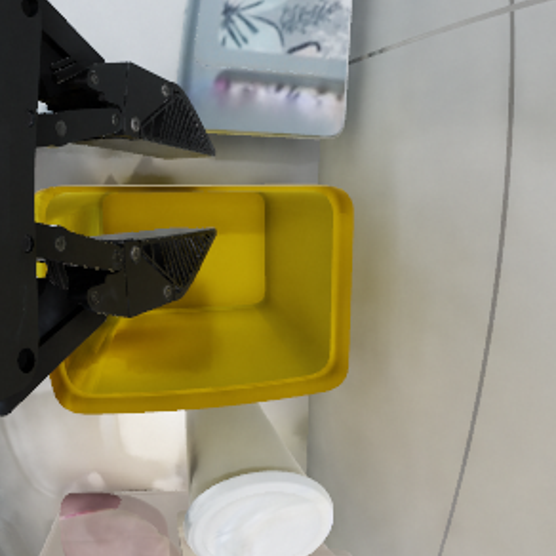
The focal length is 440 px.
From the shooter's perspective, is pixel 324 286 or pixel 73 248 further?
pixel 324 286

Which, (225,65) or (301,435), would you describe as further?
(301,435)

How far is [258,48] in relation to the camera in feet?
0.728

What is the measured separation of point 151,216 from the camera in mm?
286

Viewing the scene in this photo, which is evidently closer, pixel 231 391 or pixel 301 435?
pixel 231 391

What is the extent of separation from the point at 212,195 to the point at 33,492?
31.4 centimetres

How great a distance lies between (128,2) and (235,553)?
0.313 m

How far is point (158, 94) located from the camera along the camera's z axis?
0.142 m

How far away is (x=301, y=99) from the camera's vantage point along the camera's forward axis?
9.38 inches

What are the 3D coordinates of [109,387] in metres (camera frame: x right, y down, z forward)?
(-0.091, 0.062, 0.222)

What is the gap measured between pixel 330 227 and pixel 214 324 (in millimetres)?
116

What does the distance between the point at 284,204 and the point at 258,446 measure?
0.495ft

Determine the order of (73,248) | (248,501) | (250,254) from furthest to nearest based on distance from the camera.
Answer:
(250,254)
(248,501)
(73,248)

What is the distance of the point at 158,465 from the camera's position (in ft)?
1.134

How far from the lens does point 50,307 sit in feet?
0.367

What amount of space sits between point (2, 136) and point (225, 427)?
0.766ft

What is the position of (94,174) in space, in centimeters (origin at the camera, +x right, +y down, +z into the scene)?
(-12.5, -6.3, 27.0)

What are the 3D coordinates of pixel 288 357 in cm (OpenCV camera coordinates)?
(0.5, 4.8, 26.1)

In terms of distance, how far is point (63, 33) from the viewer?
0.098 meters

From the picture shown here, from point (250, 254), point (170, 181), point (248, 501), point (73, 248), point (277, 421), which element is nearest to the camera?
point (73, 248)

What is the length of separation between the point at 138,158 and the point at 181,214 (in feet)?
0.156

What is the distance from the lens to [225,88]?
227mm

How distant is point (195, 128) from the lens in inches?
6.93
